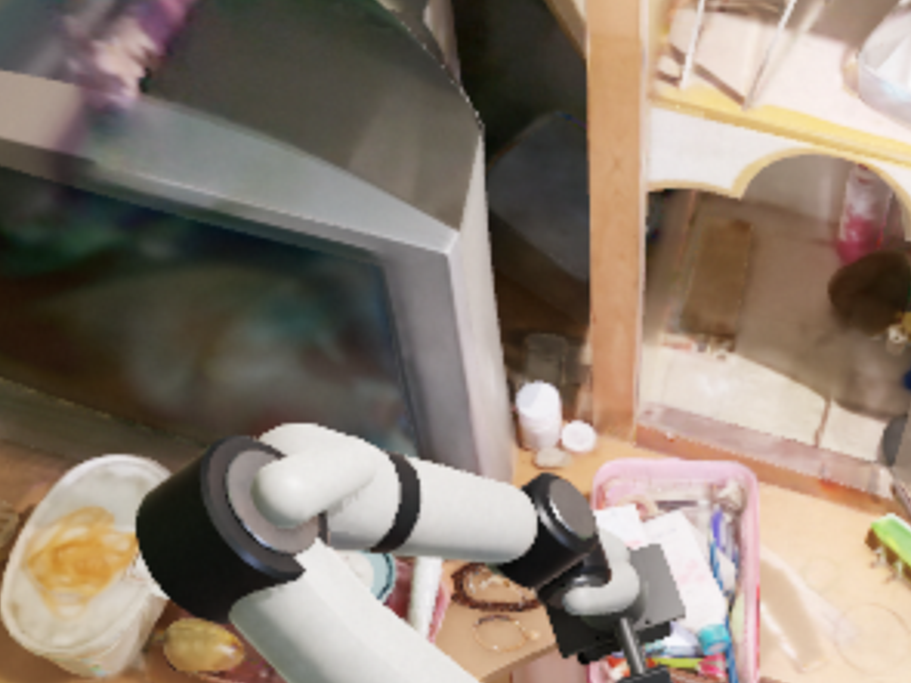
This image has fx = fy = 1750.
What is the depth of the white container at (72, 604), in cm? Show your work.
Physical size ≈ 20.0 cm
Opposite edges: (48, 657), (148, 458)
Size in the image = √((148 - 48)² + (657 - 458)²) = 223 px
Depth = focal length × physical size / size in the image = 1750 × 20.0 / 223 = 157.0 cm
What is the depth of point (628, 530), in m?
1.551
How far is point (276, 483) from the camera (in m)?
0.923
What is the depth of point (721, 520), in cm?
160.6
